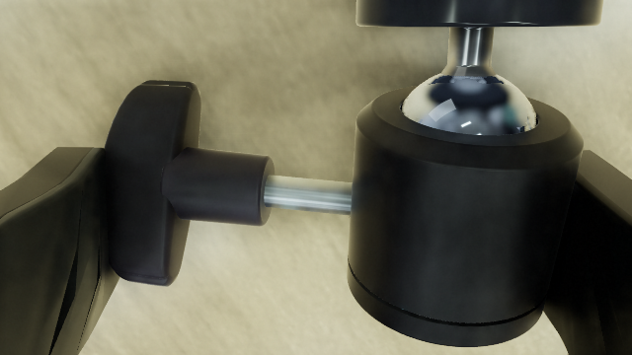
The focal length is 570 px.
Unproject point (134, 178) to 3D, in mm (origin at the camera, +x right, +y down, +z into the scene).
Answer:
(-26, 0, 81)

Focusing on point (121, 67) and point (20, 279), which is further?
point (121, 67)

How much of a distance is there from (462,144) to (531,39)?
4.5 centimetres

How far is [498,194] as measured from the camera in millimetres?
63

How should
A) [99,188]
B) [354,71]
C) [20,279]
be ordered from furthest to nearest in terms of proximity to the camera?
1. [354,71]
2. [99,188]
3. [20,279]

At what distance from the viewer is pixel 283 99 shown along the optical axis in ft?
0.334

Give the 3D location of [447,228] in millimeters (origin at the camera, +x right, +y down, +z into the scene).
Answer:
(15, 6, 65)

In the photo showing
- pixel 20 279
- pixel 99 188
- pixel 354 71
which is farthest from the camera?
pixel 354 71

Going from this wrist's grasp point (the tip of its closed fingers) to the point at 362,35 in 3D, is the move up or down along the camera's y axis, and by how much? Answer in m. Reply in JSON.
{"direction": "up", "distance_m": 0.028}

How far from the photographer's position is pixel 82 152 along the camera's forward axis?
79mm

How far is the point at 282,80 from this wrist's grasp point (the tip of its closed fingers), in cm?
2.4

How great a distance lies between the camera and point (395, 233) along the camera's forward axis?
69mm

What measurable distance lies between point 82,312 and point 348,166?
54mm

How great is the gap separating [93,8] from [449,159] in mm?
68

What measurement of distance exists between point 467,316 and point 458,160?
2.1 centimetres

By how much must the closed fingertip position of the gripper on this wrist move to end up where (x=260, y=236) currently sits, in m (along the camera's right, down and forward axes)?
(-0.012, 0.007, 0.019)

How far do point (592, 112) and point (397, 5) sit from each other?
0.058 m

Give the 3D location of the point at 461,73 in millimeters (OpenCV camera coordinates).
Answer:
(18, -13, 70)

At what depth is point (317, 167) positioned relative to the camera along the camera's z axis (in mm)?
106

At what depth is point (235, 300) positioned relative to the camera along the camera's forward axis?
0.384ft

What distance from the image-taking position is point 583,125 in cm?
10.3

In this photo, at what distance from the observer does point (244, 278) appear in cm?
11.5

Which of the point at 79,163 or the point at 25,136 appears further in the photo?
the point at 25,136

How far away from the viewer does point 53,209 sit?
65 millimetres

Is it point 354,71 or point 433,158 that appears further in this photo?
point 354,71

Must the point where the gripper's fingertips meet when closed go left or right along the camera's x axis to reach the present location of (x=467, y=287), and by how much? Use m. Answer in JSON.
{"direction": "right", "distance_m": 0.017}

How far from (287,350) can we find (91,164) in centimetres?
6.4
